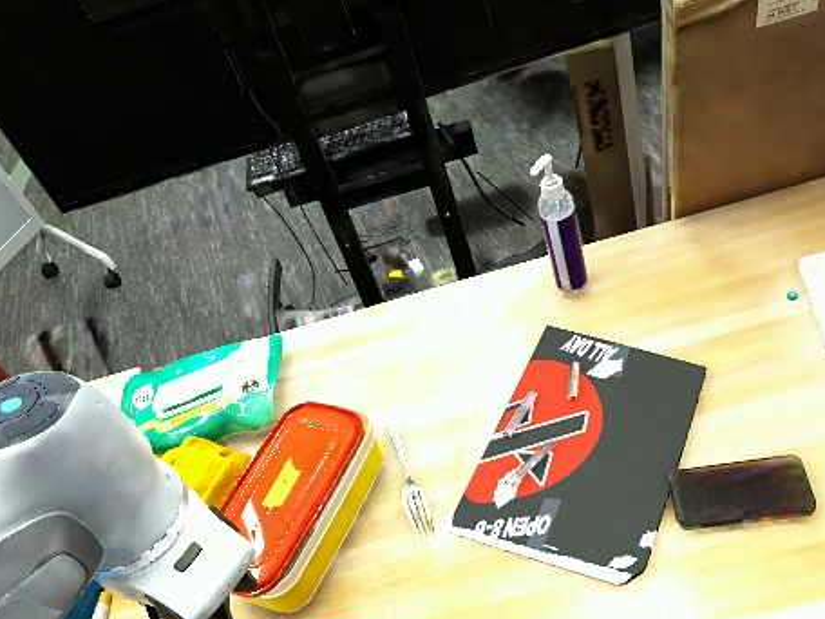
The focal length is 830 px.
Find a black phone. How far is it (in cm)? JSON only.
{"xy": [766, 487], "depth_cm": 85.1}
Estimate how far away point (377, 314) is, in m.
1.21
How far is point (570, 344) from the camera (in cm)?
106.2
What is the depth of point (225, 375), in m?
1.10
